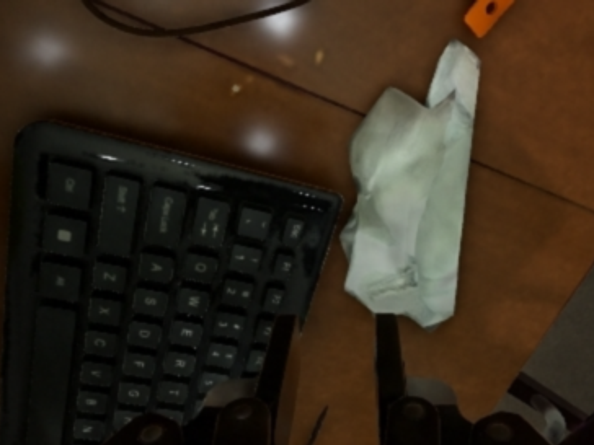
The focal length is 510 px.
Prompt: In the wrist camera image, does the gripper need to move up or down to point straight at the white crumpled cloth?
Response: Up, in the image.

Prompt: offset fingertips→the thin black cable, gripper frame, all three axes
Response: About 48mm left, 87mm up and 94mm forward.

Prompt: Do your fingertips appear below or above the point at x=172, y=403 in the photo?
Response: In the photo, the fingertips are above the point at x=172, y=403.

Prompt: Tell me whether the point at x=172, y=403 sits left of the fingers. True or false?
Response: true

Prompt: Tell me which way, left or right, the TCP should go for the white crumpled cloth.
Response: From what I can see, right.

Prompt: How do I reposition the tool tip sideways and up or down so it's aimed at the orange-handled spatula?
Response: Go 60mm right and 91mm up.

